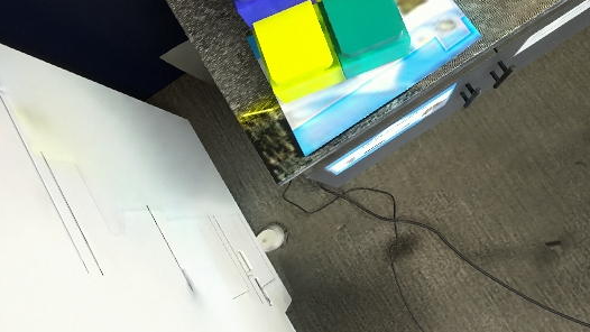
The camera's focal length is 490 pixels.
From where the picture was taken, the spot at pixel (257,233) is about 1.6 m away.
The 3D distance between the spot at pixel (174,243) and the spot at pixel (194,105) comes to 0.8 m.
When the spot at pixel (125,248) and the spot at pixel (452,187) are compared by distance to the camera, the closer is the spot at pixel (125,248).
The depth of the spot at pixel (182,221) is 1.1 m.
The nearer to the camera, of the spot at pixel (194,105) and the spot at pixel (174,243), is the spot at pixel (174,243).
